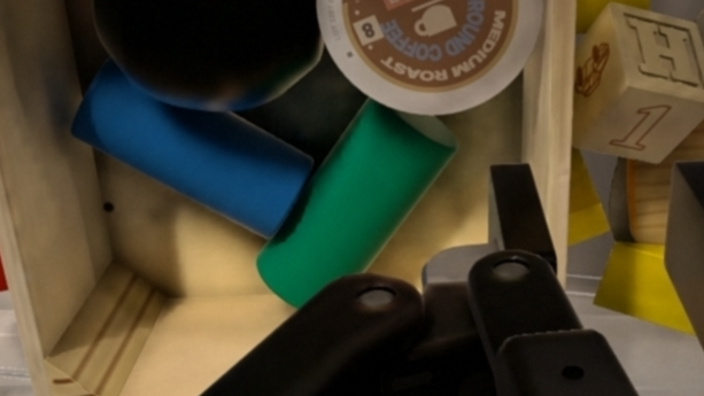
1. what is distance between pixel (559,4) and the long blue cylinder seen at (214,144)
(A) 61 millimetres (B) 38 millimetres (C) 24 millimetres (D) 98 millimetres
(D) 98 millimetres
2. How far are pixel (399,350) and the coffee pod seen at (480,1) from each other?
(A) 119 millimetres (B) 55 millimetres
(A) 119 millimetres
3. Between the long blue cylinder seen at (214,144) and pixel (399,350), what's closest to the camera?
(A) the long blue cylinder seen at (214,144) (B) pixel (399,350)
(B) pixel (399,350)
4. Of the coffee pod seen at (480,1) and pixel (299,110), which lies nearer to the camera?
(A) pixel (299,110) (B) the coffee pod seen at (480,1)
(B) the coffee pod seen at (480,1)
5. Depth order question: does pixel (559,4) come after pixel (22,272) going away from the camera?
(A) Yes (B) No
(B) No
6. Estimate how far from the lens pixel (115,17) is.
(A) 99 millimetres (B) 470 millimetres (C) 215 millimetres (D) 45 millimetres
(C) 215 millimetres
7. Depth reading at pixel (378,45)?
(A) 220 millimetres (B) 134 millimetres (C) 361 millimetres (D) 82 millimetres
(A) 220 millimetres
